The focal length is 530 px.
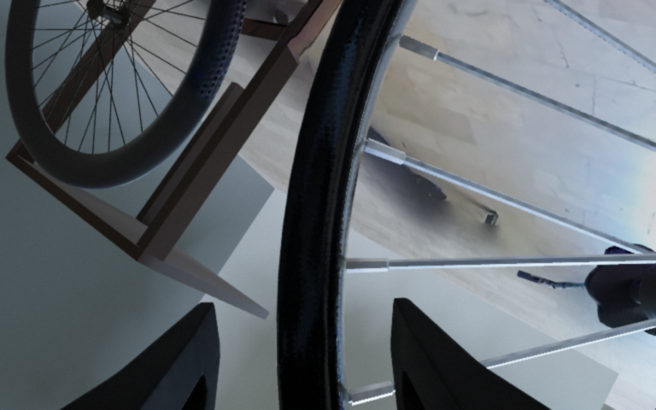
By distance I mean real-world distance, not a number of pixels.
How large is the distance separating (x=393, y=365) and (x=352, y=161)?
0.049 metres

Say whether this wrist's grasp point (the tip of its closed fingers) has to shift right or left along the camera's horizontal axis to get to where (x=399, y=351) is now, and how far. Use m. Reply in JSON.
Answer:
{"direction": "right", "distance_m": 0.019}

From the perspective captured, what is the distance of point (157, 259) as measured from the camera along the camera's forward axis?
53.58 inches

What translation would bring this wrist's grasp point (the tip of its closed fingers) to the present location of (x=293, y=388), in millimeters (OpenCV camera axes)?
(-3, 15, 4)

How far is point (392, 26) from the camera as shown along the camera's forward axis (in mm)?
136

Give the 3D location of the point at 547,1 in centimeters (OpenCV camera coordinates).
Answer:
(6.6, -6.1, 15.9)

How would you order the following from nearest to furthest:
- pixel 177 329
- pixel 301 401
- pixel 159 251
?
1. pixel 177 329
2. pixel 301 401
3. pixel 159 251

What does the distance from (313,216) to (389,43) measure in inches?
1.98

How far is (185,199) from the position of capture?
1.367m

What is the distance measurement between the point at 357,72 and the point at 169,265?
134.7 centimetres

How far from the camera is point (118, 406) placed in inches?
2.67

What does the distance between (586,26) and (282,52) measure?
4.371 feet

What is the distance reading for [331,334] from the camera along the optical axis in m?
0.122

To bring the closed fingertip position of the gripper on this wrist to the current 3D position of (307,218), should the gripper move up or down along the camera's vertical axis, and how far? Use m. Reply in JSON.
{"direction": "up", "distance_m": 0.022}

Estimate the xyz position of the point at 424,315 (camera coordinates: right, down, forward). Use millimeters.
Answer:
(18, 21, 99)

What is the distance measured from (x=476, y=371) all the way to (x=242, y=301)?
169.3 cm

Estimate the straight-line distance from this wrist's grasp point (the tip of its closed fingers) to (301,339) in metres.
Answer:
0.007

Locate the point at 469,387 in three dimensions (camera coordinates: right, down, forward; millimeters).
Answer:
(19, 24, 71)

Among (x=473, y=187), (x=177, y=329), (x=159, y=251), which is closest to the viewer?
(x=177, y=329)

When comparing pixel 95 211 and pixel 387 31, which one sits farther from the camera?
pixel 95 211

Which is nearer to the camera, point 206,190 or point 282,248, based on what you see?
point 282,248

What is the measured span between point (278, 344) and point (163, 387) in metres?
0.045

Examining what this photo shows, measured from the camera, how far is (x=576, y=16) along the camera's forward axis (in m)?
0.159

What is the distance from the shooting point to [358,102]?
0.426 feet

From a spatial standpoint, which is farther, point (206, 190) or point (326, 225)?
point (206, 190)

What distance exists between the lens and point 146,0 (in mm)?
1814

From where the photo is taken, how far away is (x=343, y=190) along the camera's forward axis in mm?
127
